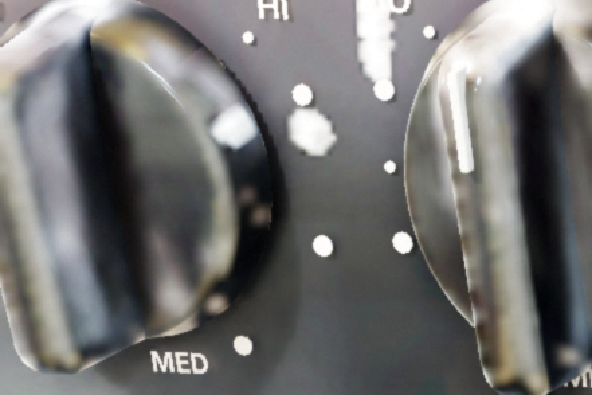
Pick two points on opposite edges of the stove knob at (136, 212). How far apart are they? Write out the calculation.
True span ≈ 5.4 cm
Opposite edges: (136, 1), (136, 342)
Span in the image = 342 - 1 = 341 px
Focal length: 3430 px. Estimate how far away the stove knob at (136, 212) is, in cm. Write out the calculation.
Distance = focal length · true span / span in the image = 3430 · 5.4 / 341 = 54.3 cm
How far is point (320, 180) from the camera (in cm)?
53.5
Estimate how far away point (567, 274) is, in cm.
50.7
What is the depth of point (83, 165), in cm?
52.9
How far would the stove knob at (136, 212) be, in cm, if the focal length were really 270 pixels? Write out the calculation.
Distance = focal length · true span / span in the image = 270 · 5.4 / 341 = 4.3 cm
